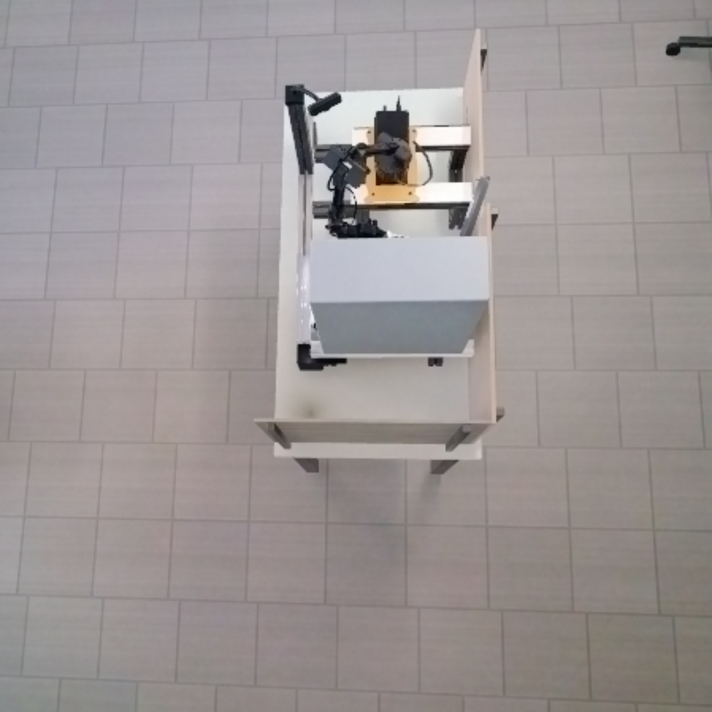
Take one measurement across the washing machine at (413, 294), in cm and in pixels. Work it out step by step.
Real span ~ 37.5 cm
Endpoints: (309, 294), (489, 294)
Span in pixels = 489 - 309 = 180 px
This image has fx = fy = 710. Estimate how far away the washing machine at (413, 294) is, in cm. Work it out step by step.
Depth = focal length * real span / span in pixels = 710 * 37.5 / 180 = 147.9 cm
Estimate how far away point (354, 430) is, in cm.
175.6
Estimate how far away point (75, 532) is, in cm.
281.3
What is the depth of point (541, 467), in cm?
270.2
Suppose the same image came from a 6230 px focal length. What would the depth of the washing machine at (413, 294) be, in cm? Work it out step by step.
Depth = focal length * real span / span in pixels = 6230 * 37.5 / 180 = 1297.9 cm
